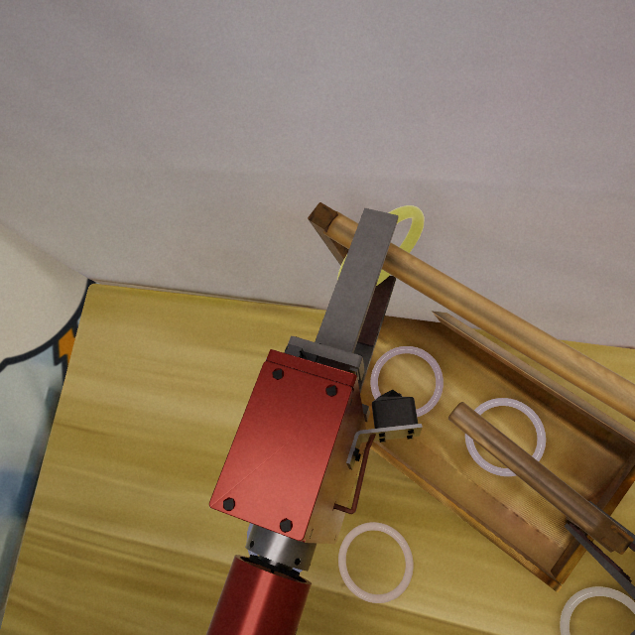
### How far from the camera would you say the white bracelet at (566,623) is, in cm? Digits only.
48.2

### Is it the yellow bracelet at (409,241) or the pale lilac bracelet at (542,441) that's farther from the camera?
pale lilac bracelet

### Is the brown wooden jewelry stand at (538,515) less than 21 centimetres from the camera?
no

### Need depth of the surface at (428,429) from the camera. In cm, please. Digits only.
54.8

